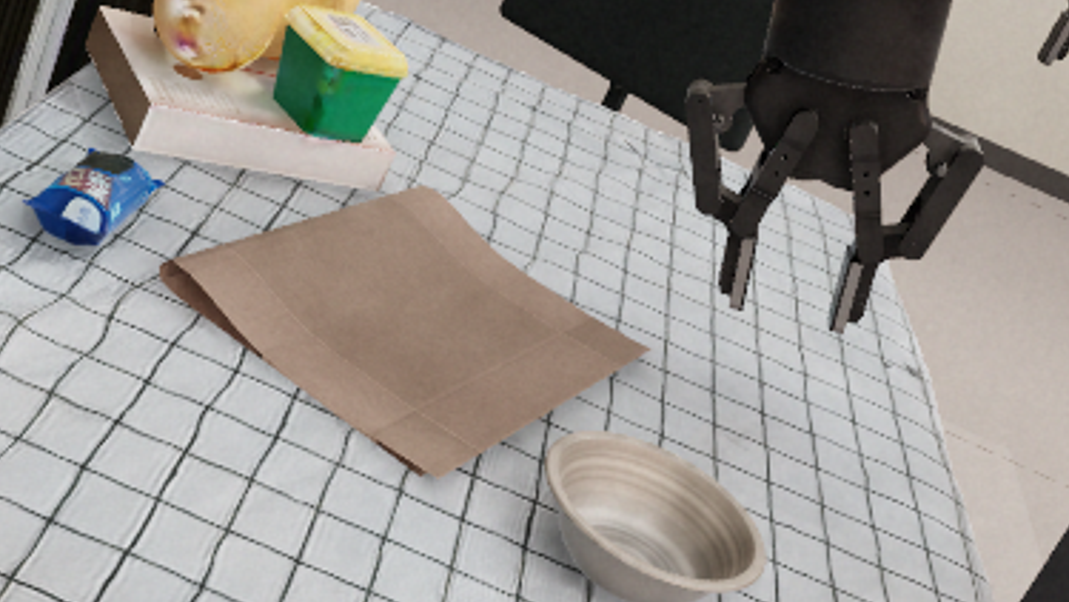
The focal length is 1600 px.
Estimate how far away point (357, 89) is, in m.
1.173
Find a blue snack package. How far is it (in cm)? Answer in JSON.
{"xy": [81, 218], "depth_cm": 97.1}
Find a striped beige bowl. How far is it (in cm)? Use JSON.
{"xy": [682, 543], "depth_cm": 93.2}
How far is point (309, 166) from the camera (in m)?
1.200
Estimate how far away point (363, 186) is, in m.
1.228
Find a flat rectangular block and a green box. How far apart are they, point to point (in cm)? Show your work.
Flat rectangular block: pixel (200, 129), depth ≈ 114.9 cm
Green box: pixel (349, 104), depth ≈ 117.8 cm
Difference in the image plane ≈ 10.6 cm
Depth difference = 117.8 − 114.9 = 2.9 cm
Straight-line distance = √(difference in the image plane² + depth difference²) = √(10.6² + 2.9²) = 11.0 cm
